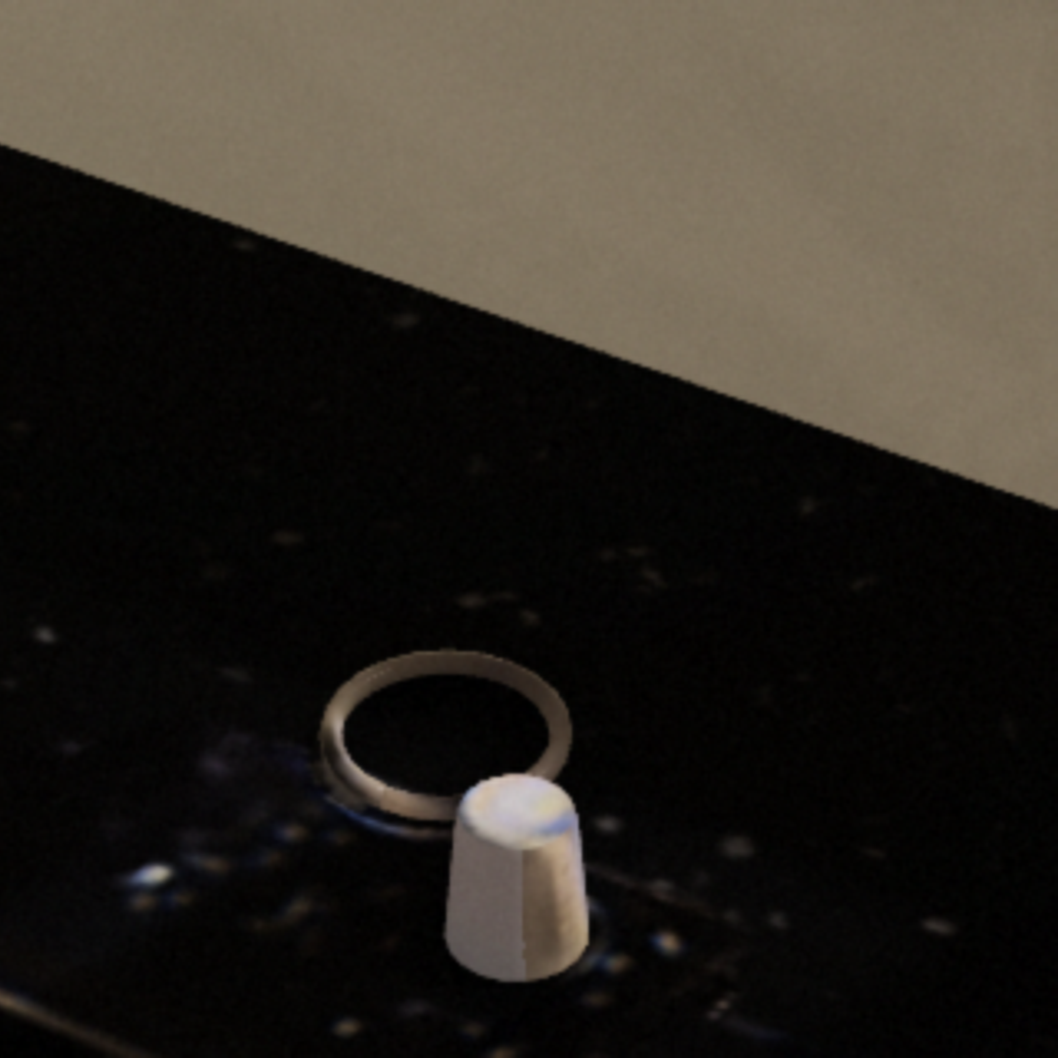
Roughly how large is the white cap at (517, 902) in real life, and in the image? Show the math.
Actual size ~ 2.2 cm
Edges: (517, 773), (517, 981)
Size in pixels = 981 - 773 = 208 px
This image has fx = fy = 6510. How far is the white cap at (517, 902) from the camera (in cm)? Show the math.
Distance = focal length * actual size / size in pixels = 6510 * 2.2 / 208 = 68.9 cm
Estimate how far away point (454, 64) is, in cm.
75.7
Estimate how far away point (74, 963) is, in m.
0.691
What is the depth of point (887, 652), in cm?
72.9
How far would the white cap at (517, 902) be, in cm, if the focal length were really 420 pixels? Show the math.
Distance = focal length * actual size / size in pixels = 420 * 2.2 / 208 = 4.4 cm
